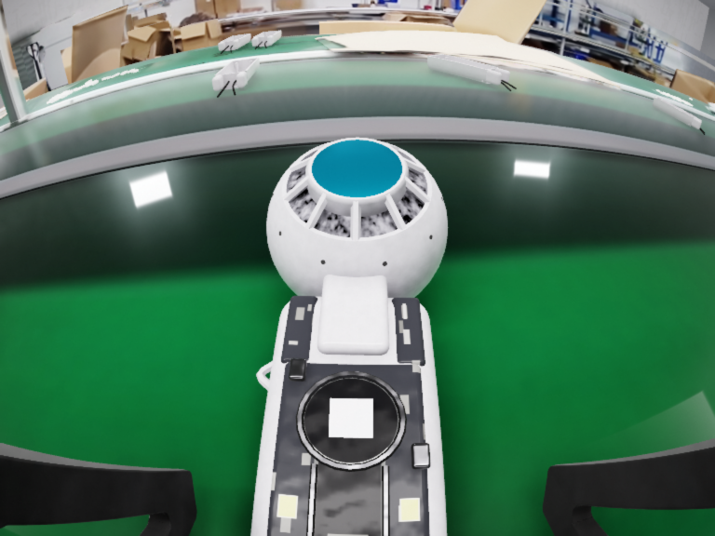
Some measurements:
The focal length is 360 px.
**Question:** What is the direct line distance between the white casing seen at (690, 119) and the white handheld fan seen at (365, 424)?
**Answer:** 823 millimetres

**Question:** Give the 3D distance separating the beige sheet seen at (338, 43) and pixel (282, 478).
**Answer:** 687 millimetres

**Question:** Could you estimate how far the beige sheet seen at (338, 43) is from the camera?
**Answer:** 577 millimetres

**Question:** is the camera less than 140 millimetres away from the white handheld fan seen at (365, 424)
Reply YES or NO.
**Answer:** YES

